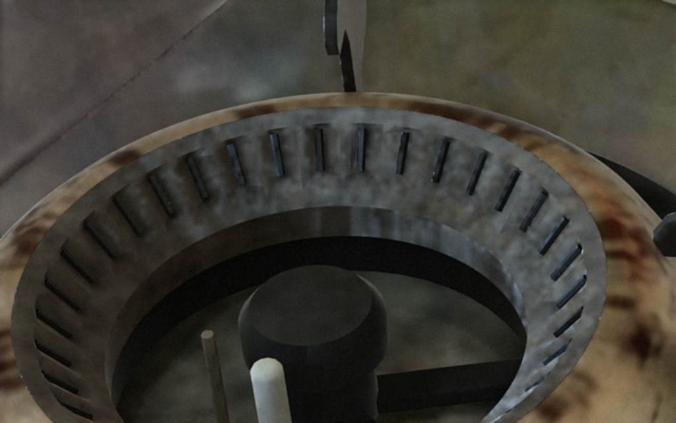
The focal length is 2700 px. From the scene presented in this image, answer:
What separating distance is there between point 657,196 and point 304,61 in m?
0.10

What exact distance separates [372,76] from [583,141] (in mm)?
57

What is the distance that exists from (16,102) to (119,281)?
111mm

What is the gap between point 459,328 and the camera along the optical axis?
21.81 inches

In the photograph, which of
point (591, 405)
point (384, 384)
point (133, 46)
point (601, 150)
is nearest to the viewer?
point (591, 405)

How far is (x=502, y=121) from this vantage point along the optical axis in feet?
1.82

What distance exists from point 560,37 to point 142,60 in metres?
0.10

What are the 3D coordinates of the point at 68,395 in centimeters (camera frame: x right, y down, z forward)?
(-5.1, 3.5, 50.9)

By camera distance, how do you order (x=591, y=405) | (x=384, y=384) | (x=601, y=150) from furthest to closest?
(x=601, y=150)
(x=384, y=384)
(x=591, y=405)

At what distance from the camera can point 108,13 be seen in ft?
2.19

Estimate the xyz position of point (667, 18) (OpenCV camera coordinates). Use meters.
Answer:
(0.078, -0.045, 0.636)

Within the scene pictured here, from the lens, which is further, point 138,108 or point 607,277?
point 138,108

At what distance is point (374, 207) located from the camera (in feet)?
1.83

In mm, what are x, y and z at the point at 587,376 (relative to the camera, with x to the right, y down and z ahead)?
(45, 30, 490)

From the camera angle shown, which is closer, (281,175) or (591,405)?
(591,405)

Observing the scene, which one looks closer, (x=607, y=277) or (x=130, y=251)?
(x=607, y=277)

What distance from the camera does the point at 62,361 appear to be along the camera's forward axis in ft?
1.71

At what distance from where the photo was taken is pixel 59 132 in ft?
2.07

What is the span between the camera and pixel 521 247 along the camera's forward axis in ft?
1.76

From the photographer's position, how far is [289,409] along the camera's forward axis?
515 mm

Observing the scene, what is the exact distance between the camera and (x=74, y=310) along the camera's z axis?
534mm

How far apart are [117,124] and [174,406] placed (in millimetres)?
102

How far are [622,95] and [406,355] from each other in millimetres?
99
